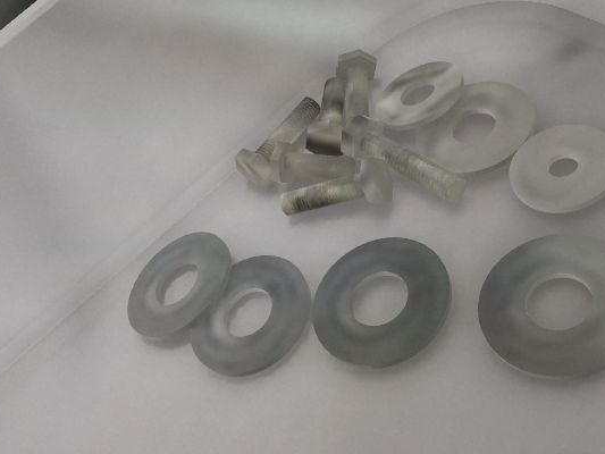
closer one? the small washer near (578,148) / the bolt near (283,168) the small washer
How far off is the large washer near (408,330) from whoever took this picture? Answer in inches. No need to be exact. roughly 6 inches
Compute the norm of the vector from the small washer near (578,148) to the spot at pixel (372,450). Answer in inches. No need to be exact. roughly 3 inches
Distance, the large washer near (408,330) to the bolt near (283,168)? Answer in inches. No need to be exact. roughly 2 inches
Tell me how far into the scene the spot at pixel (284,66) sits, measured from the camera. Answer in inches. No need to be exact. roughly 8 inches
